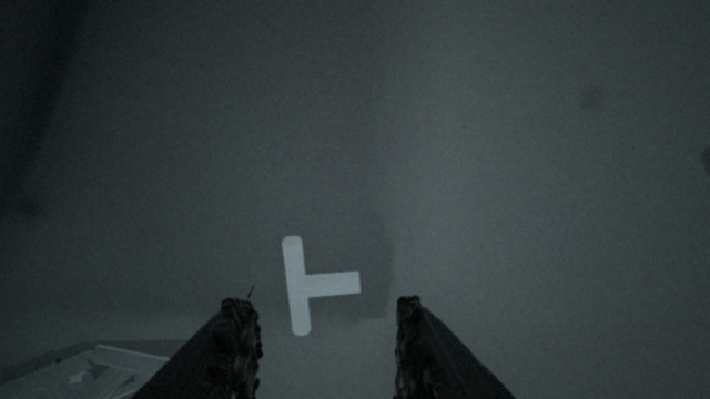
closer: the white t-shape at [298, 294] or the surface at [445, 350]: the surface at [445, 350]
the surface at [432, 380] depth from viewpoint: 69 millimeters
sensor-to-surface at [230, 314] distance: 81 millimeters
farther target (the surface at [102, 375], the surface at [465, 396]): the surface at [102, 375]
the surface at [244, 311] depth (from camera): 87 millimeters
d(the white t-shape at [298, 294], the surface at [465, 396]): 43 millimeters
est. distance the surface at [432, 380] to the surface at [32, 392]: 79 millimeters
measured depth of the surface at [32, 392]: 111 millimeters
